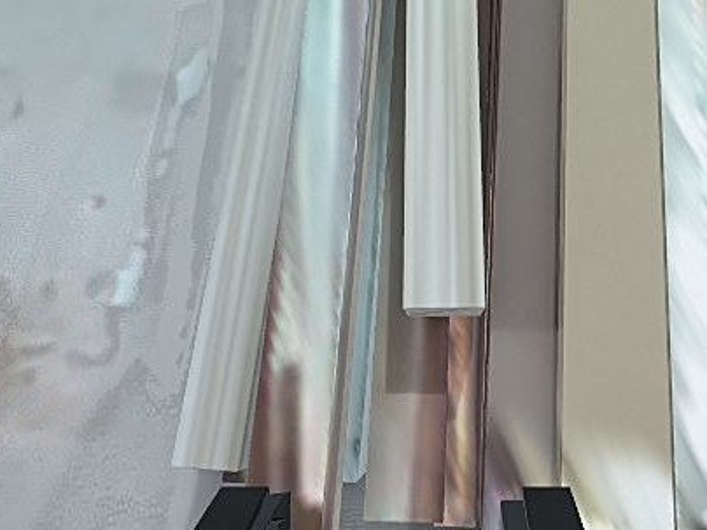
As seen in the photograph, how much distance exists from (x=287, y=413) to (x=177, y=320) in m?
0.10

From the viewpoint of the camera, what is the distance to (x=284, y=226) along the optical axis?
0.18 meters

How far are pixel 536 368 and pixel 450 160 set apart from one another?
0.07 metres

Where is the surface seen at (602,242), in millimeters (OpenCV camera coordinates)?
(76, -7, 170)

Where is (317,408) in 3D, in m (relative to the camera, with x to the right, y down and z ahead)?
(-0.007, 0.036, 0.165)

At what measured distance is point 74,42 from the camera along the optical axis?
27.9cm

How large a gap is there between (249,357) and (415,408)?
4.9 centimetres

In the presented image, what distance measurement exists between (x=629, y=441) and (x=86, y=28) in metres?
0.27

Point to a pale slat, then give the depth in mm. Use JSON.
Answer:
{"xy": [445, 130], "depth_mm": 169}

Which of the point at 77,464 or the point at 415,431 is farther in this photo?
the point at 77,464

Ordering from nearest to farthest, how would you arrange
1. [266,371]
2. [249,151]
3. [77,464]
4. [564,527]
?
[564,527] → [266,371] → [249,151] → [77,464]

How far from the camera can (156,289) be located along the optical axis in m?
0.25

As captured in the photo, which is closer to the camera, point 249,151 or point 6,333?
point 249,151

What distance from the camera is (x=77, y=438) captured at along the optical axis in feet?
0.81

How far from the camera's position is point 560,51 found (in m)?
0.19

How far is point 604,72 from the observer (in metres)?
0.18

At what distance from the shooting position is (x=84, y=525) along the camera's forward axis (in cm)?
23.9

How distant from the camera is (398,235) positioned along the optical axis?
0.19m
